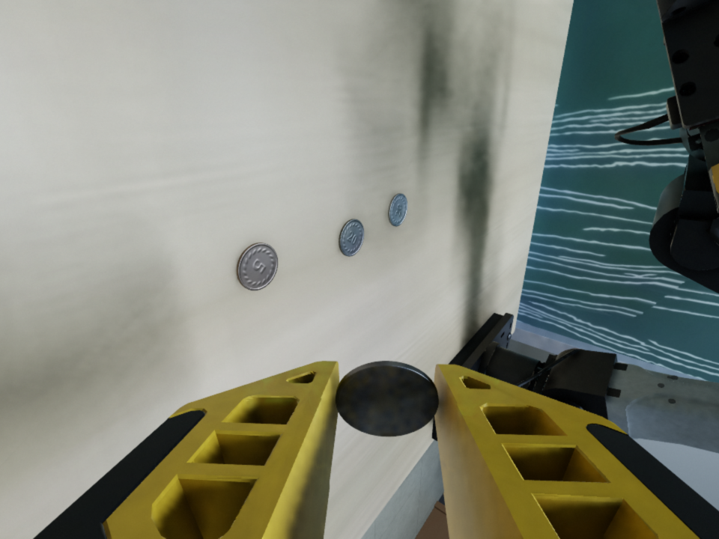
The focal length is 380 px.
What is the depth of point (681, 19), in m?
0.179
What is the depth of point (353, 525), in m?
0.353
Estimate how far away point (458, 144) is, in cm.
33.5
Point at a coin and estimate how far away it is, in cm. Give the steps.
Position in the image: (400, 406)
Endpoints: (335, 398), (438, 398)
Span in pixels = 438 − 335 = 103 px
True span ≈ 2.4 cm
Depth = focal length × true span / span in pixels = 380 × 2.4 / 103 = 8.9 cm
